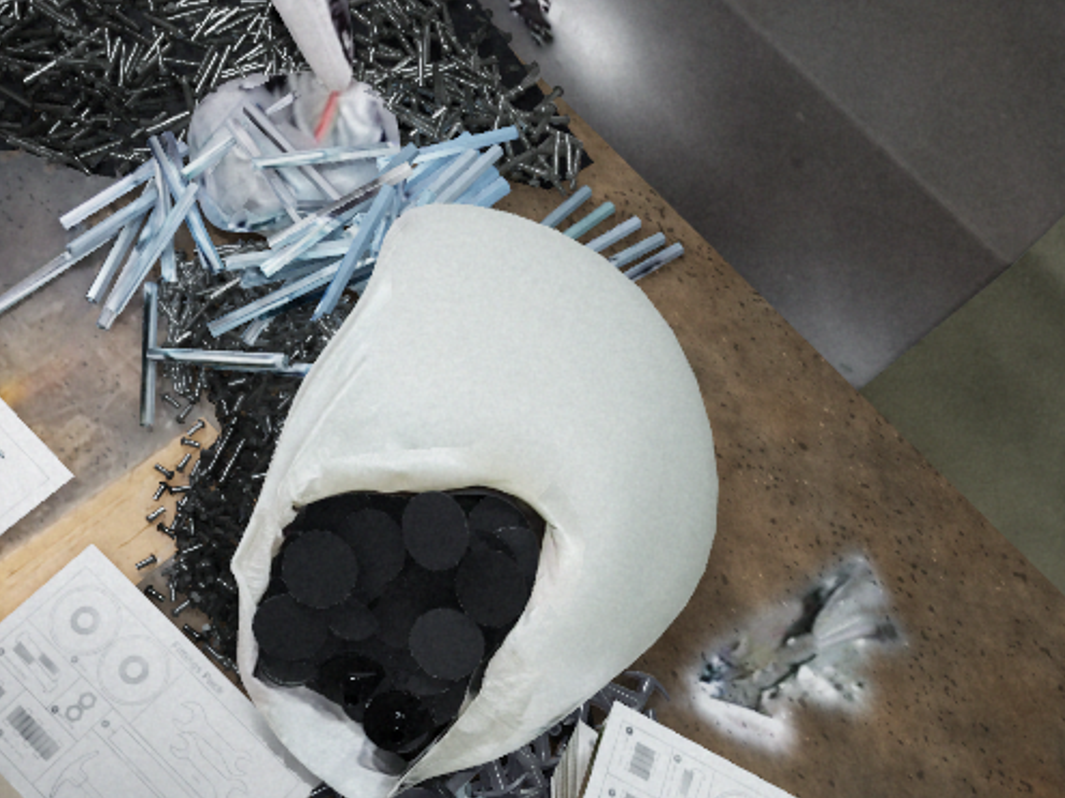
From the camera's viewpoint, the closer of the black disc at pixel (351, 691) and the plastic bag at pixel (310, 18) is the black disc.
From the white card at pixel (211, 775) to the black disc at pixel (351, 691) it is 7.5 inches.
The white card at pixel (211, 775) is at a depth of 47.9 inches.
From the image, the width of the black disc at pixel (351, 691) is estimated at 2.5 inches.
